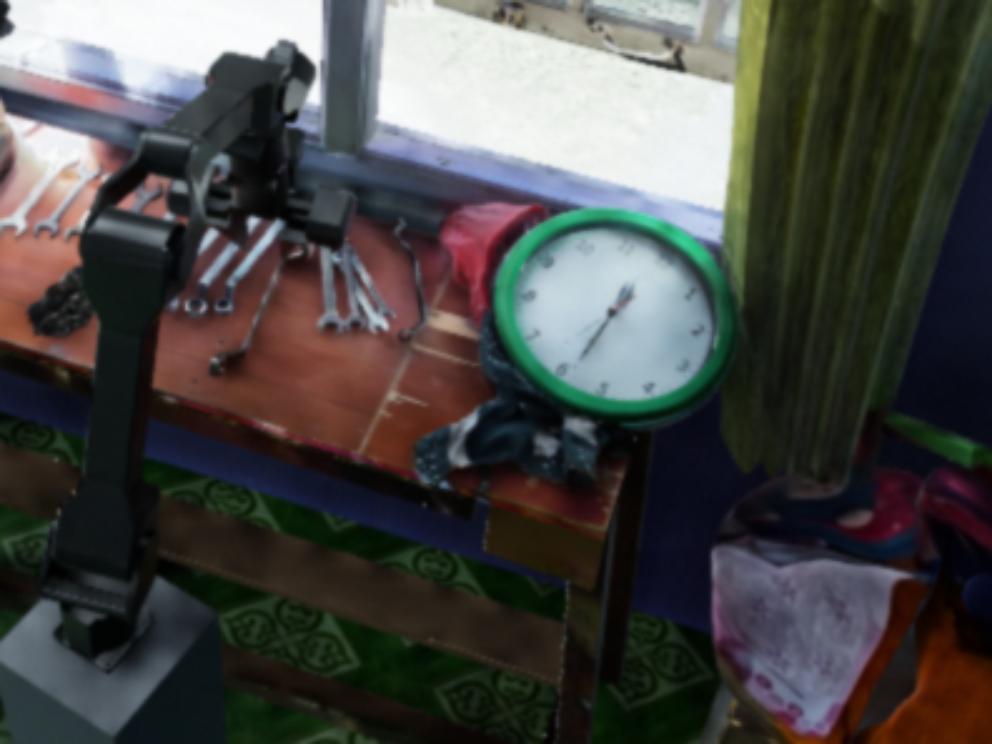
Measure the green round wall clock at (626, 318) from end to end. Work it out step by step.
Physical size ≈ 27.4 cm
Edges: (491, 283), (736, 347)
Size in pixels = √((736 − 491)² + (347 − 283)²) = 253 px
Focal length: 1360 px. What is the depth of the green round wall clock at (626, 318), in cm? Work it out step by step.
Depth = focal length × physical size ÷ size in pixels = 1360 × 27.4 ÷ 253 = 147.3 cm
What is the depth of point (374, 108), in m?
1.605
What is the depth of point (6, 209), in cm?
158.9
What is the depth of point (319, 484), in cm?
214.1
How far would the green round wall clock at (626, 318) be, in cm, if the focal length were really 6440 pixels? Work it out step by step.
Depth = focal length × physical size ÷ size in pixels = 6440 × 27.4 ÷ 253 = 697.5 cm
